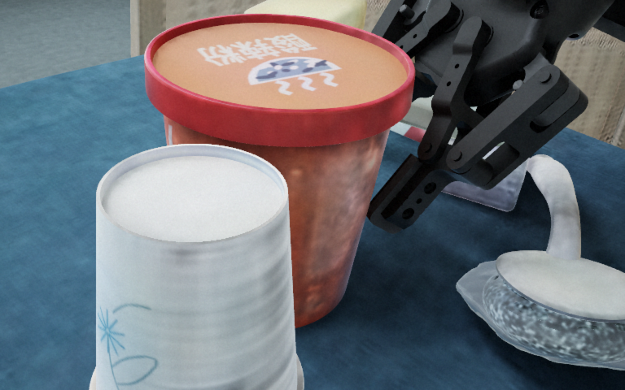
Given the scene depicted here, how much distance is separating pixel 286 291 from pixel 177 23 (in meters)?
0.510

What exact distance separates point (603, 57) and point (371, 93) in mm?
1041

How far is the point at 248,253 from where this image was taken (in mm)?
173

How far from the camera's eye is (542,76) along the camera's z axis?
26.1cm

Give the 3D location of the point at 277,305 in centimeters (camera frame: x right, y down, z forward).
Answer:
(-1.0, 3.3, 19.2)

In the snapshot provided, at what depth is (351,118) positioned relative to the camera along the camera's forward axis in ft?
0.792

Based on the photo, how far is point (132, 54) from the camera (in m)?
0.633

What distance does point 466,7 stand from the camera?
31.4cm

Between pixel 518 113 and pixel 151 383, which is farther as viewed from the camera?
pixel 518 113

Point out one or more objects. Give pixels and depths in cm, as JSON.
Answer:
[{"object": "white utensil", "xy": [517, 301], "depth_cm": 29.0}]

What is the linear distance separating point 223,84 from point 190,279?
11.1 cm

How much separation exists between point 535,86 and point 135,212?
0.169 meters

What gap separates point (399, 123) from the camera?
0.486 metres

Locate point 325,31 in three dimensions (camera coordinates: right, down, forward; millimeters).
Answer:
(7, -82, 324)

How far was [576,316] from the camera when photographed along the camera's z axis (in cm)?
27.1

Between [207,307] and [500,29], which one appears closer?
[207,307]

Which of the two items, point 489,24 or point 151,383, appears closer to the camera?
point 151,383

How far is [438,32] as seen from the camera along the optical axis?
318 mm
